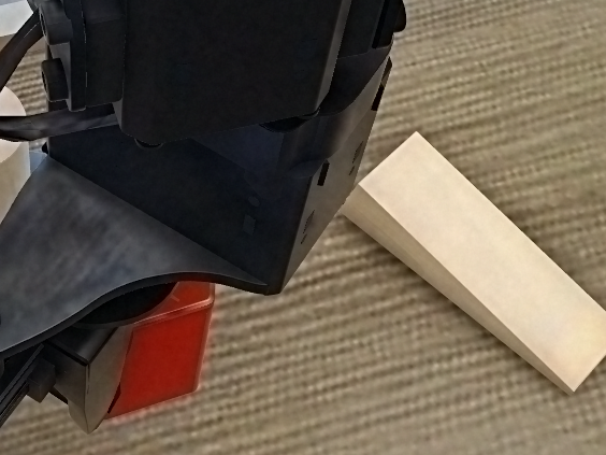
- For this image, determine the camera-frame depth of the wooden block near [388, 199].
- about 43.7 cm
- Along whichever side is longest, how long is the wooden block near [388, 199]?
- about 8.9 cm
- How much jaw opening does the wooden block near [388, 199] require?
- about 3.1 cm
